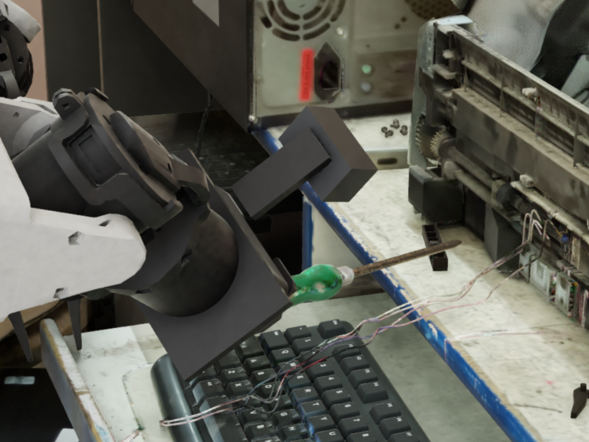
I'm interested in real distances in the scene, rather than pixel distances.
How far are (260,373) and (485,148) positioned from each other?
219 mm

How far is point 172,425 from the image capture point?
3.499 ft

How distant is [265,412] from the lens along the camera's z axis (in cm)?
103.3

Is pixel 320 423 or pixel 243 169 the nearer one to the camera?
pixel 320 423

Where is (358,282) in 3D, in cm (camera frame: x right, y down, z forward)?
(5.1, 4.9, 126.9)

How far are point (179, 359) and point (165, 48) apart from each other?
1317 mm

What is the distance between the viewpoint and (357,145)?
0.79 m

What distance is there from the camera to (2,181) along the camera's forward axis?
0.62 m

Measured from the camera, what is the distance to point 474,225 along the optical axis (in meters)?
1.14

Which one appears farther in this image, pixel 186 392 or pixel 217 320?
pixel 186 392

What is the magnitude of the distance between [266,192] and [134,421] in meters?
0.35

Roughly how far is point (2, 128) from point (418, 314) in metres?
0.40

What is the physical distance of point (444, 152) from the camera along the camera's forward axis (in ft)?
3.69

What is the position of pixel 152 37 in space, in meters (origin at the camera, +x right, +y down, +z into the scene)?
(-0.182, -0.236, 2.056)

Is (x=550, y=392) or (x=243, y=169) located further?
(x=243, y=169)

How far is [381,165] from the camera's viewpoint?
49.40 inches

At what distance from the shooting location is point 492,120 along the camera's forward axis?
1039 millimetres
